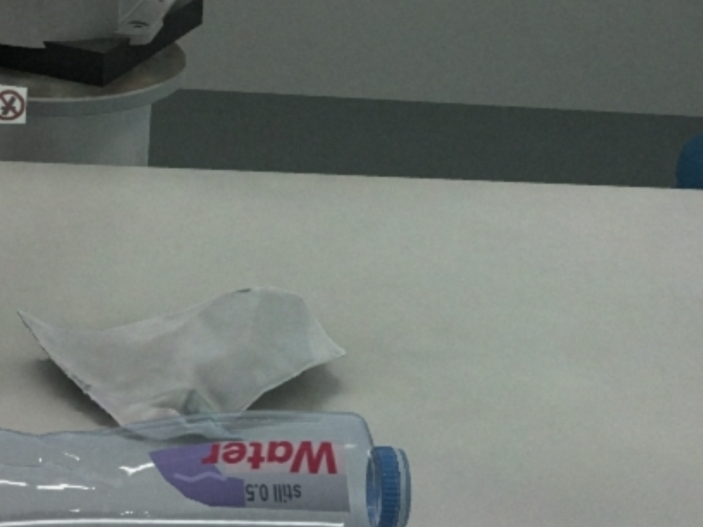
The distance between the camera and the crumpled white wrapper at (x=246, y=354) comes out to 63.0 cm.
The distance from the camera to the surface at (x=148, y=254) is 77.7 cm.
Looking through the camera, the surface at (x=107, y=43) is about 106.3 cm away.
